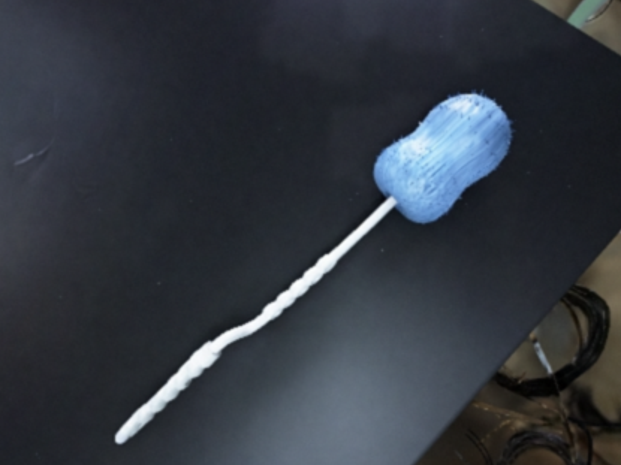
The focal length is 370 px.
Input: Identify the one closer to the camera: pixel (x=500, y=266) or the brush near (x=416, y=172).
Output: brush near (x=416, y=172)
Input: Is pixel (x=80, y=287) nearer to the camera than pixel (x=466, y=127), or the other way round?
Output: pixel (x=466, y=127)
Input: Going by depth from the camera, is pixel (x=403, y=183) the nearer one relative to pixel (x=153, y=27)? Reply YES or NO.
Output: YES
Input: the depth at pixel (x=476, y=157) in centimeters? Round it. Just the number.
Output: 23
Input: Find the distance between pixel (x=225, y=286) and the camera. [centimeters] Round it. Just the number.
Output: 28
